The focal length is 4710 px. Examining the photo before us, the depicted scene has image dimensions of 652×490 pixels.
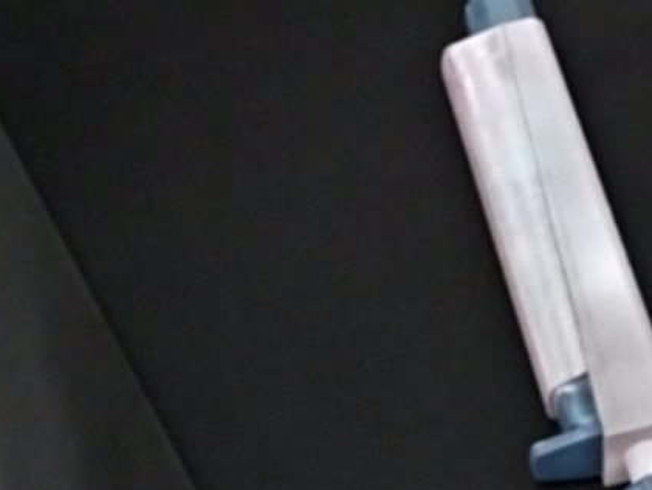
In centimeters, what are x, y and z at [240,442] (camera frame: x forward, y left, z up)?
(110.7, 2.0, -4.6)

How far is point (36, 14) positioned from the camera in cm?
117.8

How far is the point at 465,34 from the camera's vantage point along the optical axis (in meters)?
1.169

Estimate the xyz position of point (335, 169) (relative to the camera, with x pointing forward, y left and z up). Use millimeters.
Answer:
(1149, -2, 18)

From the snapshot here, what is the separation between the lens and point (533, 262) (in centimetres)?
110.6

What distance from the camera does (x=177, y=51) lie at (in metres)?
1.170

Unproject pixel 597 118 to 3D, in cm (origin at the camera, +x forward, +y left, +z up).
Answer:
(115.4, -6.6, 3.1)

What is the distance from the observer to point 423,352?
111.9 cm

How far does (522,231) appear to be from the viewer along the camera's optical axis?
1111mm

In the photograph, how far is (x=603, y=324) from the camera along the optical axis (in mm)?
1092

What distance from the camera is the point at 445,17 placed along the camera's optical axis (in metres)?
1.172

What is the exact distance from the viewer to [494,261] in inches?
44.57
